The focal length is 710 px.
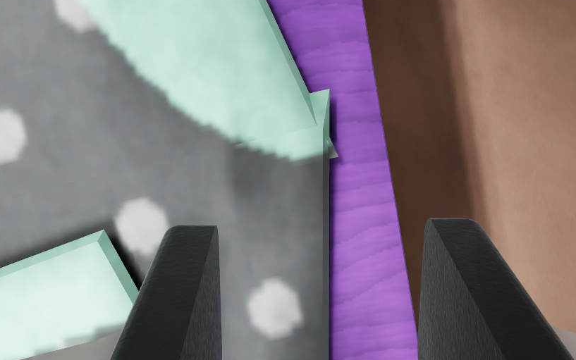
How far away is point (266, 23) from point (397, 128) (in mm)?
115

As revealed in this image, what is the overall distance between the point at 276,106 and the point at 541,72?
13.5cm

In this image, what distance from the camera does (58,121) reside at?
0.113 meters

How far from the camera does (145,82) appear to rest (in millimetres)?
112

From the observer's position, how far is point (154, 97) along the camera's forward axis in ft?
0.369

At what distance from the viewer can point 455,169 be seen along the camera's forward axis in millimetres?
222

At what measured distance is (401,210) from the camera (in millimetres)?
223

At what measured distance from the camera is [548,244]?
225 mm

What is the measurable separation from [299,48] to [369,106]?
0.59 inches

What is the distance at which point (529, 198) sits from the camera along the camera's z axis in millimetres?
223

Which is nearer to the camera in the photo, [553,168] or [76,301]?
[76,301]

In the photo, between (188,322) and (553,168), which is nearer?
(188,322)

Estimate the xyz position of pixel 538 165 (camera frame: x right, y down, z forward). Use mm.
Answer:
(78, -5, 222)

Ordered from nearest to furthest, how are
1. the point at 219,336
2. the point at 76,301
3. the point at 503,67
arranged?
1. the point at 219,336
2. the point at 76,301
3. the point at 503,67

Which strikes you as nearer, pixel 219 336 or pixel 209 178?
pixel 219 336

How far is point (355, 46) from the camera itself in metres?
0.117

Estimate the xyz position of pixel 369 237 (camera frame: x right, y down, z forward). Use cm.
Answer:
(1.4, 1.0, 12.0)

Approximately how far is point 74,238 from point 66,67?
2.7 cm

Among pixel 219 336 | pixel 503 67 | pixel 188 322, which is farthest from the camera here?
pixel 503 67

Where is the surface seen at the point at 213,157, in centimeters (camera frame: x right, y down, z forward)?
(-1.2, -0.4, 11.4)

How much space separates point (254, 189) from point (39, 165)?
0.035 meters

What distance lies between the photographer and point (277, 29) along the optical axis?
0.372 feet

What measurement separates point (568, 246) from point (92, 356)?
7.61 inches
